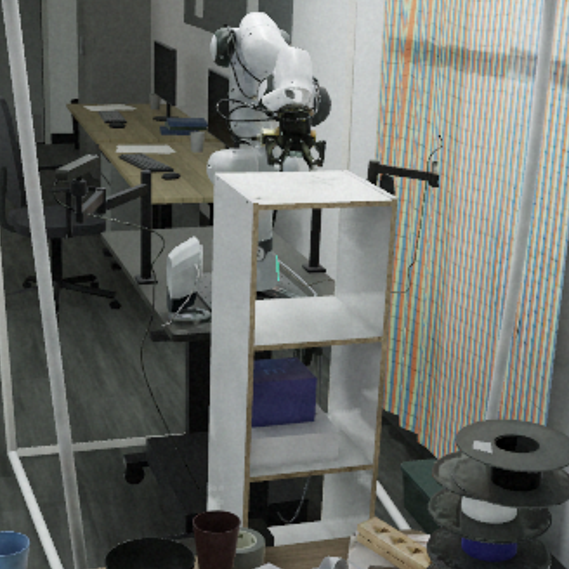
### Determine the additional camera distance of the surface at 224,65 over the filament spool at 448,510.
1.23m

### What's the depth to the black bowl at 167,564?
2.22m

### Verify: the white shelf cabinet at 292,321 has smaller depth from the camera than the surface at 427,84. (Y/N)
Y

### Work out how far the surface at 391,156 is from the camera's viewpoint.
4.45m

